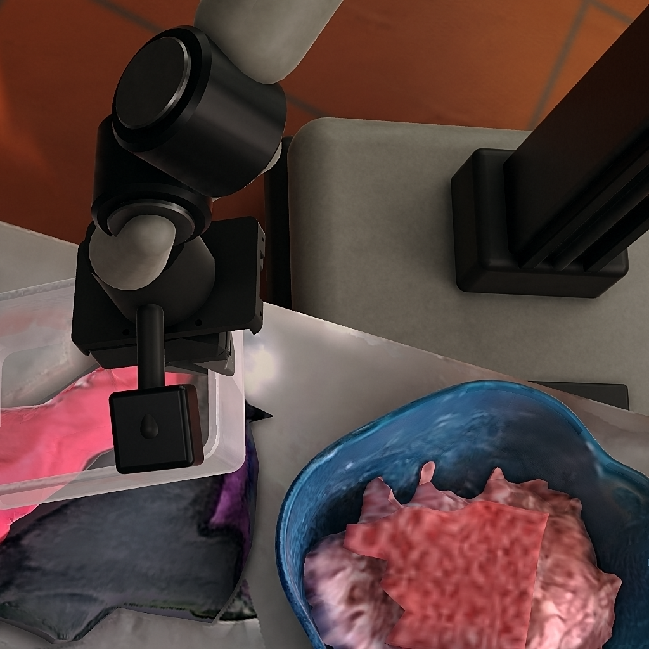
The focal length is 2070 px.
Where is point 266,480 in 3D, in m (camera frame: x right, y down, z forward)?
(-0.039, 0.105, 1.395)

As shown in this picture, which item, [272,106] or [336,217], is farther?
[336,217]

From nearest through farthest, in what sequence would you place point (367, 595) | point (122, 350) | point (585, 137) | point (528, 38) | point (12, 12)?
point (122, 350) < point (367, 595) < point (585, 137) < point (12, 12) < point (528, 38)

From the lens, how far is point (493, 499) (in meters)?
1.409

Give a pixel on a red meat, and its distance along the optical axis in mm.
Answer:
(452, 556), 1329 mm

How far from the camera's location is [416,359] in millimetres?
1448

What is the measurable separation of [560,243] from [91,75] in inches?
23.87

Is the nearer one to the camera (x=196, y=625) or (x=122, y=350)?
(x=122, y=350)

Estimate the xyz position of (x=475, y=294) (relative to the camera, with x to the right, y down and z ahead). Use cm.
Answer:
(15.4, -3.1, 210.7)

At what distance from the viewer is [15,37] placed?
2266 mm

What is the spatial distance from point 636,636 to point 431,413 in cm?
19.9

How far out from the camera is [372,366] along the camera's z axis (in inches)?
56.60

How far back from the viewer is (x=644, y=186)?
1828 millimetres

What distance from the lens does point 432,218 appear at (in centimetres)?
211.9

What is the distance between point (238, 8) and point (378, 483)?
53.5 centimetres

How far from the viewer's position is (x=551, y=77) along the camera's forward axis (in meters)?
2.420

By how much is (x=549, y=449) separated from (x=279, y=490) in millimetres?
184

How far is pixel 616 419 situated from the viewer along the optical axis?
57.98 inches
